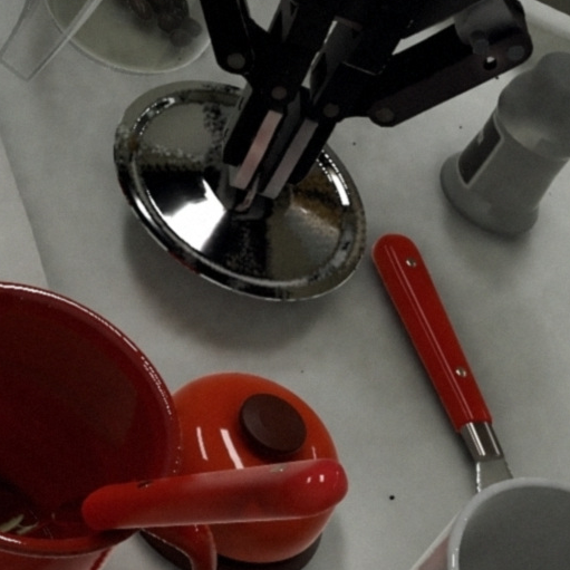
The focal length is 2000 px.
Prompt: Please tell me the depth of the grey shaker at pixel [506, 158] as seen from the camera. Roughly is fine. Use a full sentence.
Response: From the lens, the grey shaker at pixel [506, 158] is about 77 cm away.

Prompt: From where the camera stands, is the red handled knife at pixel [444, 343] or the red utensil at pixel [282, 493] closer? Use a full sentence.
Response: Checking the red handled knife at pixel [444, 343] against the red utensil at pixel [282, 493], the one with less depth is the red utensil.

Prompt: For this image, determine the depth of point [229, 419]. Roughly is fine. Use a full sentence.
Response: The distance between the camera and point [229, 419] comes out to 62 cm.

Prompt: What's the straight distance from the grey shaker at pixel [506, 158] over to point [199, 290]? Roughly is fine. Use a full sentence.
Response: The straight-line distance between the grey shaker at pixel [506, 158] and point [199, 290] is 14 cm.

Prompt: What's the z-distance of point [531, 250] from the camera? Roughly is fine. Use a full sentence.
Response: The depth of point [531, 250] is 80 cm.

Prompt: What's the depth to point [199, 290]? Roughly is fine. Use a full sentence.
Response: Along the camera's viewing axis, point [199, 290] is 71 cm out.

